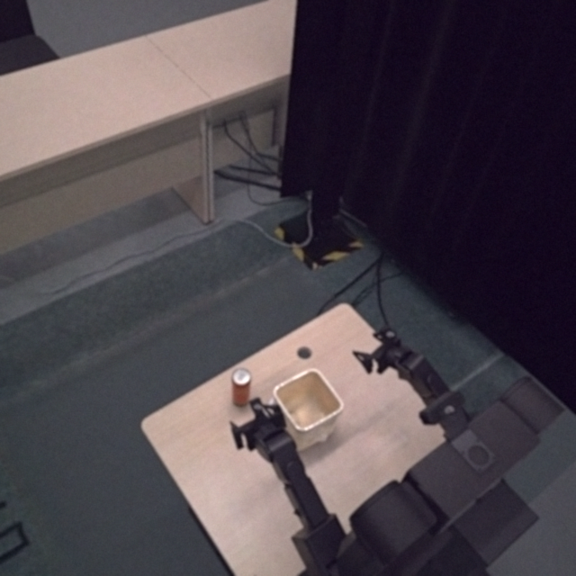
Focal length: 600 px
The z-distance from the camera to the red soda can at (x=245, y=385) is 5.6 feet.
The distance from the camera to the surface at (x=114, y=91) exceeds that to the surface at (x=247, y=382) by 2.8 feet.
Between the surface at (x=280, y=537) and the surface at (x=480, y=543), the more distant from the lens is the surface at (x=280, y=537).
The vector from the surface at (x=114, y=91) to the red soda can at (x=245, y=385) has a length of 5.0 feet.
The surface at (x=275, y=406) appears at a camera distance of 5.0 feet.
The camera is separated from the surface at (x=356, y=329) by 6.7 feet.
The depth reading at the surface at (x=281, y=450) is 4.6 feet.
